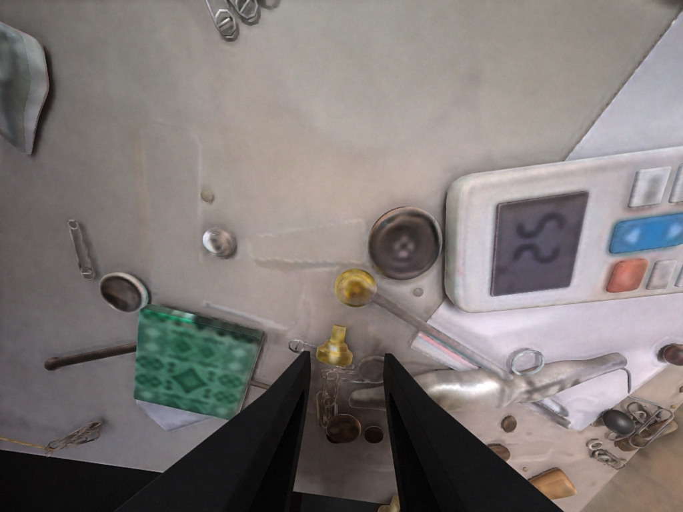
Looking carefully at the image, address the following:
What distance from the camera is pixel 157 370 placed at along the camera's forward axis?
117 mm

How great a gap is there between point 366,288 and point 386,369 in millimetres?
35

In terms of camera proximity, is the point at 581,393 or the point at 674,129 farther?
the point at 581,393

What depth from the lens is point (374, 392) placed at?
0.410 ft

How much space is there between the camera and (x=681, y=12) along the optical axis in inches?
2.84

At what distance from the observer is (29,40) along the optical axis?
0.249 feet

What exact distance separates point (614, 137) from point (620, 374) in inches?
4.85

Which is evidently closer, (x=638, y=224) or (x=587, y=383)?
(x=638, y=224)

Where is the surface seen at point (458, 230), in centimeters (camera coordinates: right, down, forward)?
(4.4, -1.0, 8.3)

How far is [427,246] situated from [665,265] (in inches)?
3.22

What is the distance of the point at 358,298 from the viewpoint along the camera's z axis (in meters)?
0.106

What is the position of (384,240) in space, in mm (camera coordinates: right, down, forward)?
(19, -7, 97)

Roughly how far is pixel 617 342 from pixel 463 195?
0.122 metres

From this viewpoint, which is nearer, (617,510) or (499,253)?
(499,253)

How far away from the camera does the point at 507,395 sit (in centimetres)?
11.0

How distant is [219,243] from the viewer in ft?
0.315

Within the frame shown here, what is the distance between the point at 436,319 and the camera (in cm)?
11.2
